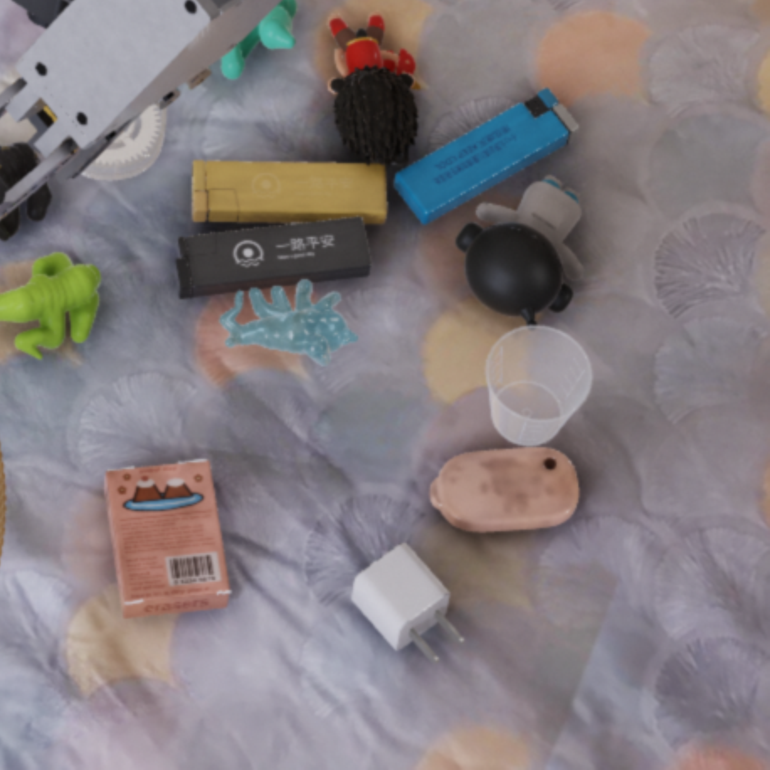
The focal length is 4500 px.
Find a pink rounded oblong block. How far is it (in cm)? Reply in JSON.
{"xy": [537, 501], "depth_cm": 179.9}
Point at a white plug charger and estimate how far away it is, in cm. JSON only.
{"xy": [412, 595], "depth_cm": 176.0}
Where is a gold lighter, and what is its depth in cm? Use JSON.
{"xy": [300, 202], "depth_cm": 185.2}
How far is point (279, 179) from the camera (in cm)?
185.7
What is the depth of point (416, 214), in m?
1.862
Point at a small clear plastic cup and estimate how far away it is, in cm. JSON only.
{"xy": [548, 392], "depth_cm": 183.1}
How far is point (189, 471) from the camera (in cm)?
178.9
